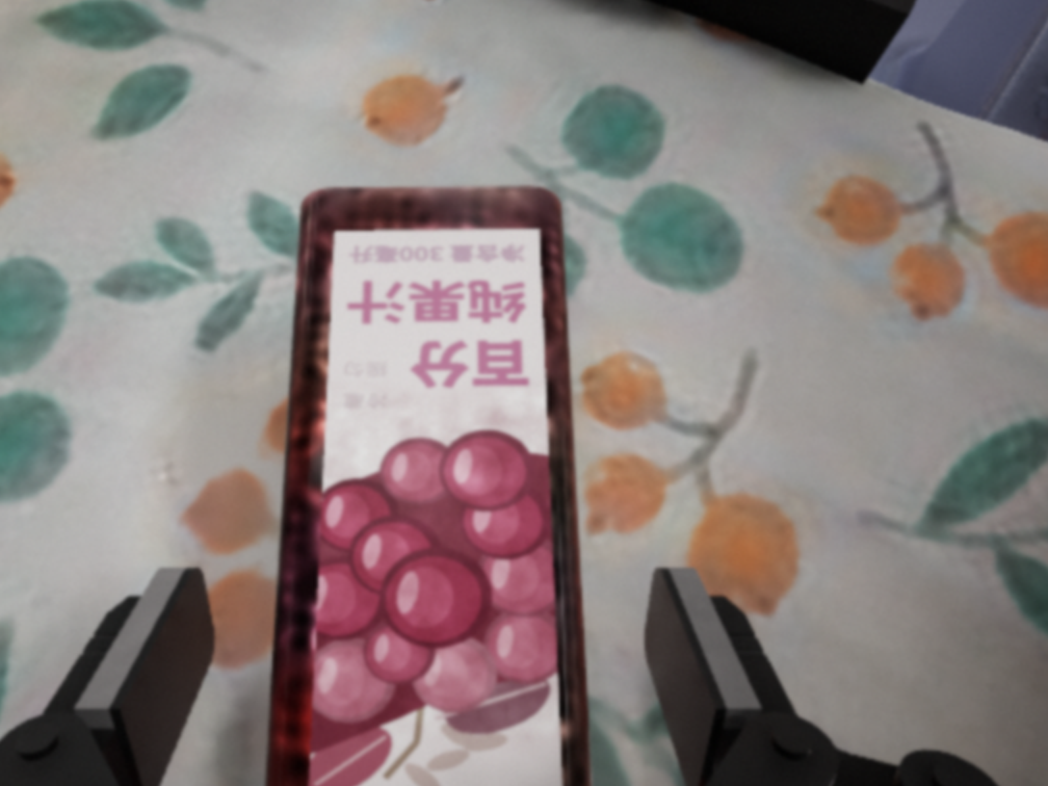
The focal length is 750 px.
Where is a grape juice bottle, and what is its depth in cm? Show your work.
Location: (462, 726)
Edge pixels: (280, 523), (579, 539)
Size in the image = √((579 − 280)² + (539 − 523)²) = 299 px
Real size ≈ 5.3 cm
Depth = focal length × real size ÷ size in the image = 750 × 5.3 ÷ 299 = 13.3 cm
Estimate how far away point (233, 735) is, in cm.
17.6
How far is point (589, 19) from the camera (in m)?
0.23
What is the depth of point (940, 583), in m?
0.19
